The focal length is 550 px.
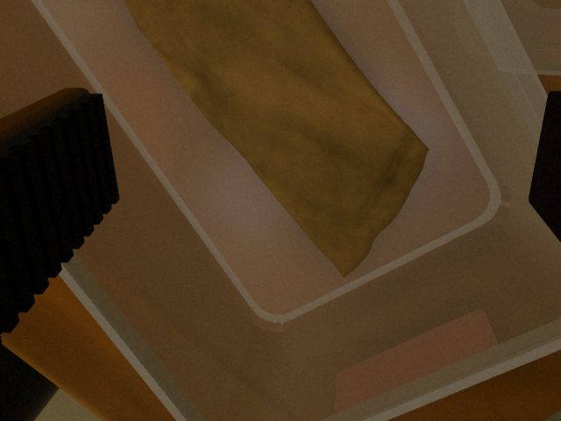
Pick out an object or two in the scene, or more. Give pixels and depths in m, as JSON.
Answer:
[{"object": "yellow cloth", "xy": [285, 60], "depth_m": 0.143}]

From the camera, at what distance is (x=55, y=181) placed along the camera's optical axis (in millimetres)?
79

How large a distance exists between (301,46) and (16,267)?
0.094m

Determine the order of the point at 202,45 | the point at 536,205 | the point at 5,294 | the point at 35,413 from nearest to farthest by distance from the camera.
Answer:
the point at 5,294, the point at 536,205, the point at 202,45, the point at 35,413

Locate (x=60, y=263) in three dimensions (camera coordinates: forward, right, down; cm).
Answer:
(8.1, -3.2, 0.8)

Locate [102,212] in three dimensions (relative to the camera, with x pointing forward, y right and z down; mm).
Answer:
(98, -32, 0)

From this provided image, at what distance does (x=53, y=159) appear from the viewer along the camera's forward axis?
0.078 m

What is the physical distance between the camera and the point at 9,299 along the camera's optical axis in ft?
0.223

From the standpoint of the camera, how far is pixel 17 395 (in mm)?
392

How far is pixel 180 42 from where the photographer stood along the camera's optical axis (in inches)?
5.70

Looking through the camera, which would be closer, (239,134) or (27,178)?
(27,178)

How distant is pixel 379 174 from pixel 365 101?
2.0cm

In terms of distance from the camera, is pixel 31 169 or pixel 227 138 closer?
pixel 31 169

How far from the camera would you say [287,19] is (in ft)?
0.450

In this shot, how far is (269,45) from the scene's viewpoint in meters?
0.141

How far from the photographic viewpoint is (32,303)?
0.241 feet

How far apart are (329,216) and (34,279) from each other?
0.096 metres
